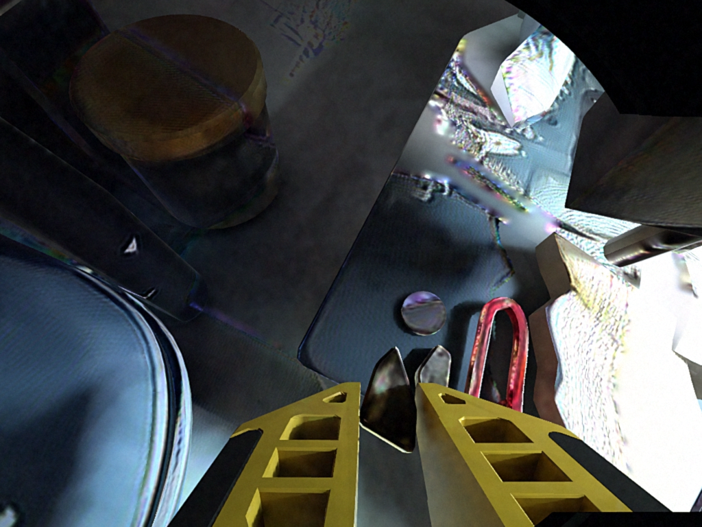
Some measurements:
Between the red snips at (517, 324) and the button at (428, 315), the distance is 1.5 inches.
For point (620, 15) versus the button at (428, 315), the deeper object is the button at (428, 315).
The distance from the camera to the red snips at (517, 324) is 5.8 inches.
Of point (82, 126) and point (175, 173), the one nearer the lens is point (175, 173).
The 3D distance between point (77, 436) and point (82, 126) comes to 10.3 inches.
